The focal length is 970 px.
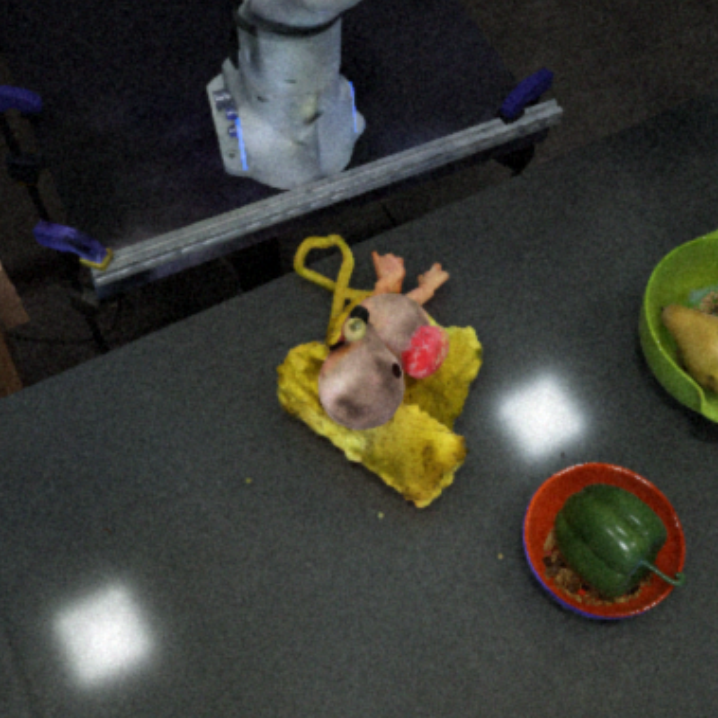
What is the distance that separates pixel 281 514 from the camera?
88.5cm

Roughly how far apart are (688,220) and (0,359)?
759 mm

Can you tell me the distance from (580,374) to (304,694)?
1.322 ft

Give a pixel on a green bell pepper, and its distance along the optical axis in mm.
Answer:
[626, 531], 776 mm

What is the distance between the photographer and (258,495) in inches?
35.18

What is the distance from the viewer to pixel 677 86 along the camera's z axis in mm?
2409

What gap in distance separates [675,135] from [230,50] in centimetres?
52.1

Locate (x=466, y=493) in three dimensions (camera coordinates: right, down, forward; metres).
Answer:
(0.100, 0.124, 0.895)

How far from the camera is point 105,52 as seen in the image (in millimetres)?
1276

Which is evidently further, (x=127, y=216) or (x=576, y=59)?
(x=576, y=59)

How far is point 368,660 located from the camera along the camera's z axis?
0.82 meters

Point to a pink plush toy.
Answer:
(366,338)

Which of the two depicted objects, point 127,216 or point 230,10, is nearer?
point 127,216

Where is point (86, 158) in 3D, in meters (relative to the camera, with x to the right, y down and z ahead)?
(-0.336, -0.247, 1.189)

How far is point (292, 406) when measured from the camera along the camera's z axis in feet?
2.93

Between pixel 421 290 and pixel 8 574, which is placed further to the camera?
pixel 421 290

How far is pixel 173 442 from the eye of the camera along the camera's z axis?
3.017ft

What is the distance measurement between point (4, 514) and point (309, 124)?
52.8 cm

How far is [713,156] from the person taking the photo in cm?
110.0
